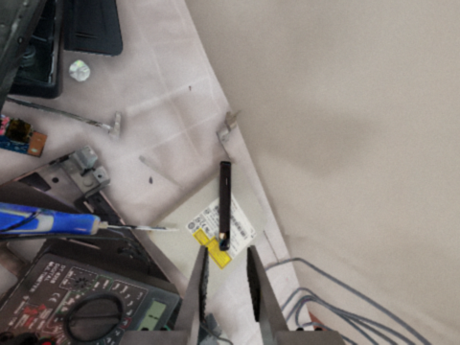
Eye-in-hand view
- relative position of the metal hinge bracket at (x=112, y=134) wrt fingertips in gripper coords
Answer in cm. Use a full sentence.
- 10.1 centimetres left, 10.1 centimetres up and 3.0 centimetres forward to get there.
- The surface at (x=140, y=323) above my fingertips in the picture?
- No.
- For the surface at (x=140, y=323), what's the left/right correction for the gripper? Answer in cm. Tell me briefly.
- I'd say 7.9 centimetres left.
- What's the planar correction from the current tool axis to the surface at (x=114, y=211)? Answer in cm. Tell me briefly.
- Go 10.5 centimetres left and 3.1 centimetres up.
